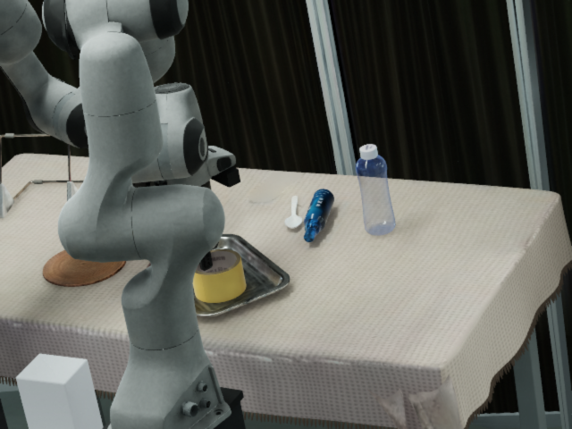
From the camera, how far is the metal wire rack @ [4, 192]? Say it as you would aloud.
three hundred ninety-seven centimetres

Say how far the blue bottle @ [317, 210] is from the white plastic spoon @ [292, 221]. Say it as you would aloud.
eight centimetres

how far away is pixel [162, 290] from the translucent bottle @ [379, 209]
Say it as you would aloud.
sixty-seven centimetres

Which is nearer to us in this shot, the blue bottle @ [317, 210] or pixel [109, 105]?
pixel [109, 105]

